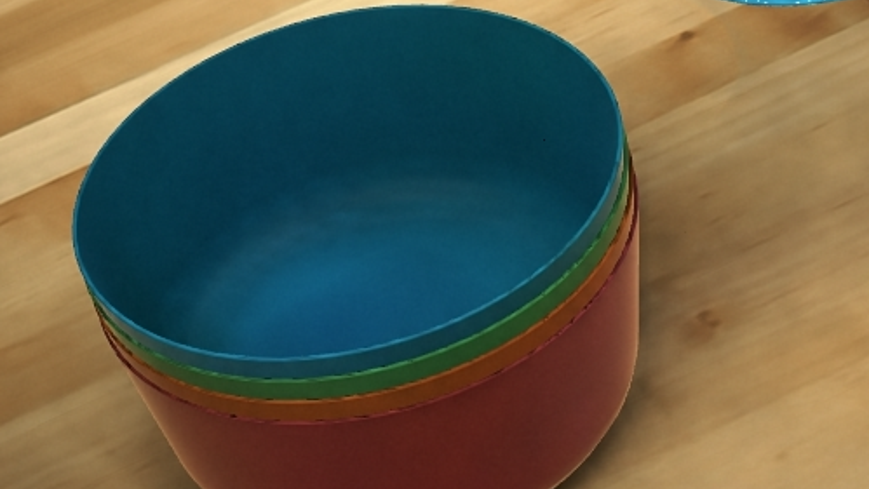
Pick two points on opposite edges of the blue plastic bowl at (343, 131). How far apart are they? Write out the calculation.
Real size ≈ 11.9 cm
Edges: (85, 279), (618, 102)
Apparent size = √((618 − 85)² + (279 − 102)²) = 562 px
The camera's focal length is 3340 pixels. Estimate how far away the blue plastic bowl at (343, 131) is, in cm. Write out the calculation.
Distance from the camera = focal length × real size / apparent size = 3340 × 11.9 / 562 = 70.7 cm
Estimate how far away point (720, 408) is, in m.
0.720
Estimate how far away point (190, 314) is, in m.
0.738
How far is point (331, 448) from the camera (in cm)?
66.7
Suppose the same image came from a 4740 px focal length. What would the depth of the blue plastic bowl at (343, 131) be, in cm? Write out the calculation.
Distance from the camera = focal length × real size / apparent size = 4740 × 11.9 / 562 = 100.4 cm
